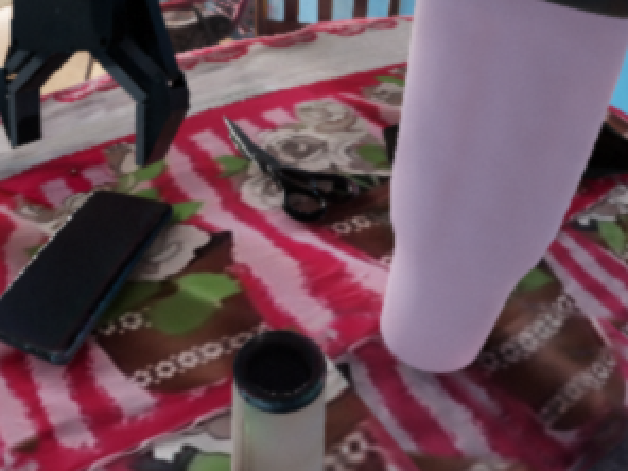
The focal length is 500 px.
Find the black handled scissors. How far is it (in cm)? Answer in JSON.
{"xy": [257, 158], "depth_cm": 44.1}
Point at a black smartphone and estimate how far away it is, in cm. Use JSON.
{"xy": [113, 238], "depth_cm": 35.7}
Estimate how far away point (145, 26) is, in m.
0.258
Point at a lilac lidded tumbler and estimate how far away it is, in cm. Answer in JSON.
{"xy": [467, 234], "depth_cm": 19.8}
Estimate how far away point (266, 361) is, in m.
0.182
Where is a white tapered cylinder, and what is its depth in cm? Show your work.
Location: (281, 378)
Opposite edges: (231, 420), (324, 423)
Apparent span = sqrt((324 - 231)^2 + (423 - 420)^2) = 93 px
Physical span: about 3.5 cm
Distance from the camera = focal length * physical span / apparent span = 500 * 3.5 / 93 = 18.8 cm
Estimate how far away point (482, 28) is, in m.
0.146
